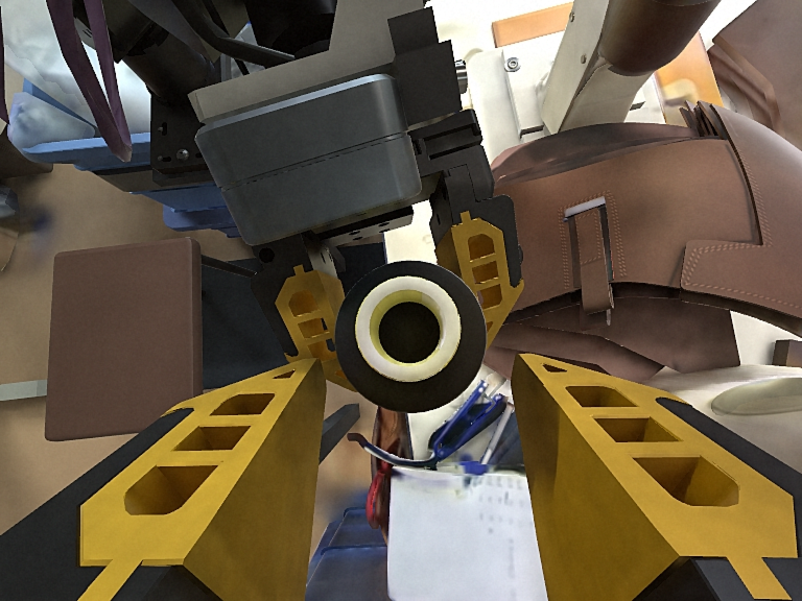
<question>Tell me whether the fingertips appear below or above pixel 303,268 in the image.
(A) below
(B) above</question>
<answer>(A) below</answer>
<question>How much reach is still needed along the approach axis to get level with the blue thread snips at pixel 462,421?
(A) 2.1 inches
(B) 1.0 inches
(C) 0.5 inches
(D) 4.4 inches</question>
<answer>(D) 4.4 inches</answer>
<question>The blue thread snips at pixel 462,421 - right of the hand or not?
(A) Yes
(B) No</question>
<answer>(A) Yes</answer>
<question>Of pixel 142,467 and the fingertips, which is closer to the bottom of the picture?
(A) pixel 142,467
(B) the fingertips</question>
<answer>(A) pixel 142,467</answer>
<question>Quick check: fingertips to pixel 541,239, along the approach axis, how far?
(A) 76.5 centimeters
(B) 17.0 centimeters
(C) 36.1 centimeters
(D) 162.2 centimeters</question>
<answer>(B) 17.0 centimeters</answer>
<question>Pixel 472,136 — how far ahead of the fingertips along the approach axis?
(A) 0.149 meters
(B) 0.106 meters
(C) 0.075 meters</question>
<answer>(C) 0.075 meters</answer>
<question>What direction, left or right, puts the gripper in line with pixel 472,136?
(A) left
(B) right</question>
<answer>(B) right</answer>
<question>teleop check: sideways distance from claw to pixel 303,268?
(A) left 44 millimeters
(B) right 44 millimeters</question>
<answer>(A) left 44 millimeters</answer>
